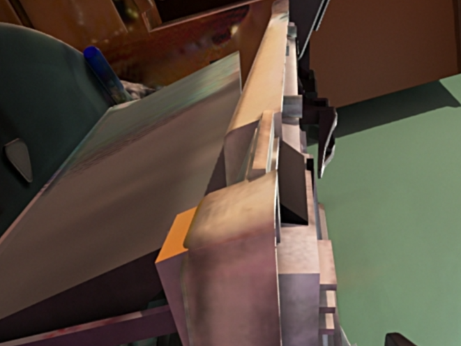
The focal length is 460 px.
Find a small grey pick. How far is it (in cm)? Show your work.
Pixel: (14, 156)
Opposite edges: (12, 141), (25, 181)
Size in pixels = sqrt((25 - 12)**2 + (181 - 141)**2) = 42 px
True size ~ 2.5 cm
Depth = focal length * true size / size in pixels = 460 * 2.5 / 42 = 27.4 cm
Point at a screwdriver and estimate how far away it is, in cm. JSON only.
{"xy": [100, 67], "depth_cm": 43.0}
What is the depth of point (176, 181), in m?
0.193
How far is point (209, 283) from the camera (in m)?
0.074
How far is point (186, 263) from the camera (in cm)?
7.4
